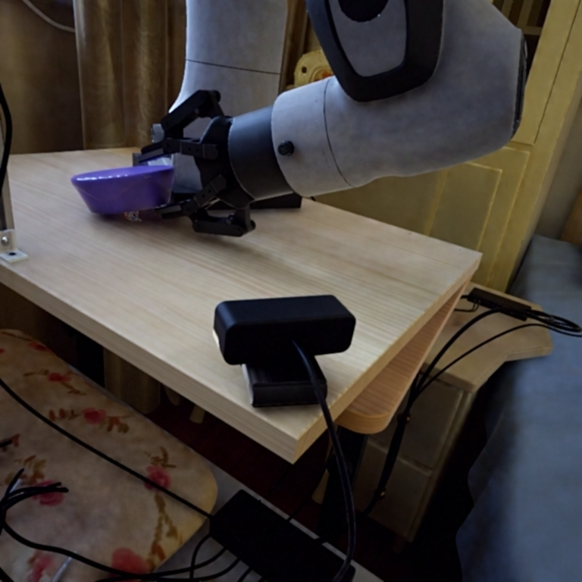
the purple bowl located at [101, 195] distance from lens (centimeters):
45.3
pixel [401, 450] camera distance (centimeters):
84.1
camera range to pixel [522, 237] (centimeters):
134.4
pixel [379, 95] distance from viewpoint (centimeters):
31.5
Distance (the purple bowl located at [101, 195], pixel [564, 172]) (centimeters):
159.9
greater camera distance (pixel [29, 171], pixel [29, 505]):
pixel [29, 171]
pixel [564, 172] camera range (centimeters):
157.2
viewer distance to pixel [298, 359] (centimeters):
27.5
